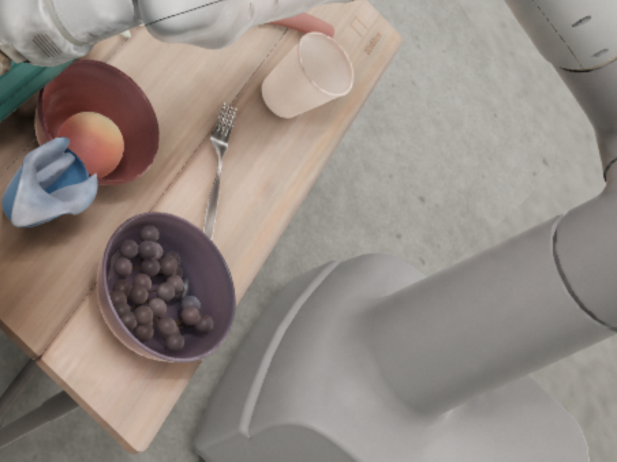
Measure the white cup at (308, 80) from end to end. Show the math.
Real span ≈ 12.0 cm
Endpoints: (275, 114), (342, 47)
Span in pixels = √((342 − 275)² + (114 − 47)²) = 95 px
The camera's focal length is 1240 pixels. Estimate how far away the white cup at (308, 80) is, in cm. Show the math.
Distance = focal length × real span / span in pixels = 1240 × 12.0 / 95 = 156.6 cm
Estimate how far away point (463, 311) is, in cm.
157.0
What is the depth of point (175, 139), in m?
1.463
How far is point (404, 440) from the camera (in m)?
1.704
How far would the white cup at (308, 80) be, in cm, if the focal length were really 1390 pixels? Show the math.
Distance = focal length × real span / span in pixels = 1390 × 12.0 / 95 = 175.6 cm
